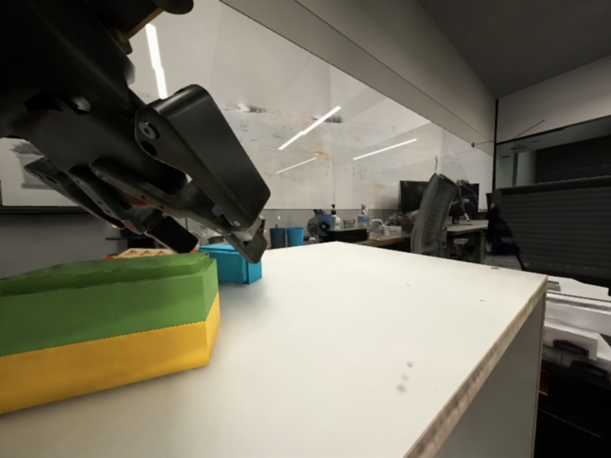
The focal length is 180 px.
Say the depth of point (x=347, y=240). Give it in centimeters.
86.2 centimeters
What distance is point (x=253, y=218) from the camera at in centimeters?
9.3 centimeters
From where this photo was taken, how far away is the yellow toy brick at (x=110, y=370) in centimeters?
6.6 centimeters
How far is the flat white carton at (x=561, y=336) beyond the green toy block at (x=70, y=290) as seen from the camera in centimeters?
36.9 centimeters
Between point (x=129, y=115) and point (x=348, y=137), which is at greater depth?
point (x=348, y=137)
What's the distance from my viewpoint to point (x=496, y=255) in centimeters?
97.8 centimeters
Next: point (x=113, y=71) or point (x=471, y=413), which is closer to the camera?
point (x=113, y=71)
